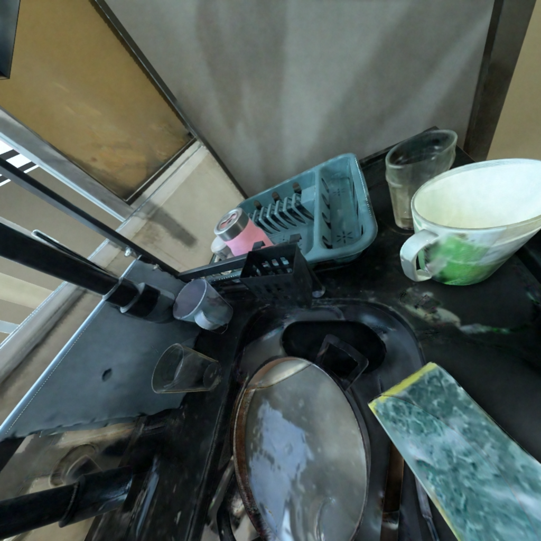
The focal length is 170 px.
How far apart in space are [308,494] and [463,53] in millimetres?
770

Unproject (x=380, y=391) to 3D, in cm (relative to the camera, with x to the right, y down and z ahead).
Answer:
(19.6, 21.6, 30.3)

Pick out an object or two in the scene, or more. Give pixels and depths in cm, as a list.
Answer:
- small glass (206, 373): 28.5 cm
- black tube (68, 495): 17.2 cm
- teal drying rack (351, 245): 25.5 cm
- black utensil holder (288, 294): 22.2 cm

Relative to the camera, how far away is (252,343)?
375mm

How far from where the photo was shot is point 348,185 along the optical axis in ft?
1.39

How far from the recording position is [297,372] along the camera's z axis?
29.4 cm

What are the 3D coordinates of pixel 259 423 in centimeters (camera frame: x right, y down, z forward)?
(-1.8, 25.9, 28.7)

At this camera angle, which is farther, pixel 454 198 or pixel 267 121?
pixel 267 121

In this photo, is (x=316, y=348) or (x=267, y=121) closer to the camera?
(x=316, y=348)

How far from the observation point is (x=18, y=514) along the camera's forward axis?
147 millimetres

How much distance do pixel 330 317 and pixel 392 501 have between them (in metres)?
0.25

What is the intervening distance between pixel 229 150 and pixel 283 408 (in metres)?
0.69

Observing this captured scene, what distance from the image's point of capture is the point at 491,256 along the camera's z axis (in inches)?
6.16

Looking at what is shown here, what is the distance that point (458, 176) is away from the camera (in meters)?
0.18

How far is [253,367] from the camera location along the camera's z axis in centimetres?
36.3

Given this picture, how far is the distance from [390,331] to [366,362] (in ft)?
0.30

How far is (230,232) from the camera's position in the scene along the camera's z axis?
0.31 meters

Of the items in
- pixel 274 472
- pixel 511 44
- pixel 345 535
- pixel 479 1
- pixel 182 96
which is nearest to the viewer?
pixel 345 535
